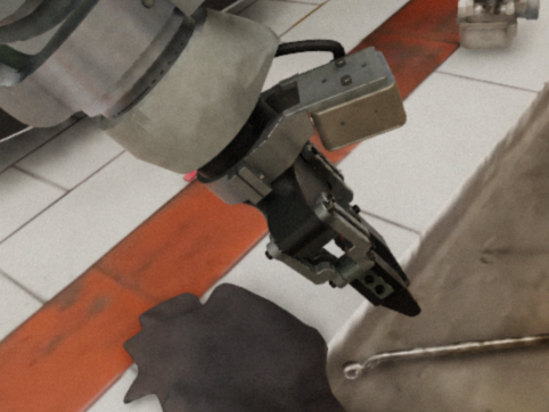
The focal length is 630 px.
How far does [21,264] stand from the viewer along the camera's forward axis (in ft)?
1.720

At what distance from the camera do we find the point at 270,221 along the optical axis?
31.0cm

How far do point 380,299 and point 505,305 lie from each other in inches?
5.50

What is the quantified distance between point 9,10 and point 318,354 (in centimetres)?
26.3

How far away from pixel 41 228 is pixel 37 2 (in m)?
0.353

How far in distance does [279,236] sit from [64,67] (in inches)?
4.93

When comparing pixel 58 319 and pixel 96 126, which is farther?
pixel 96 126

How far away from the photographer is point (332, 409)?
1.198ft

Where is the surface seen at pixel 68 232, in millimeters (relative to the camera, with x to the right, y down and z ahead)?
(-180, 23, 545)

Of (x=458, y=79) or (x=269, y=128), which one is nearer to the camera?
(x=269, y=128)

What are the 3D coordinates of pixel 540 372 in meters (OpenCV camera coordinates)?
(0.169, 0.106, 0.415)

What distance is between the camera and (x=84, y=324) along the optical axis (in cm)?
45.7

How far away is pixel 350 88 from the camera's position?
29.3cm

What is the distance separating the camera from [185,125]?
0.901 feet

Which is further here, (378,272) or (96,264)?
(96,264)

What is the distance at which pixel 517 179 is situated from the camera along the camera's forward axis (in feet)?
1.815

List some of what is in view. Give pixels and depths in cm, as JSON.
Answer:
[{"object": "silver double ring spanner", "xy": [448, 348], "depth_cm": 42.8}, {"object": "grey metal carburetor", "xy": [486, 17], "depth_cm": 61.4}]

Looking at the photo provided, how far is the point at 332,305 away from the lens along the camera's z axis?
43.2 centimetres
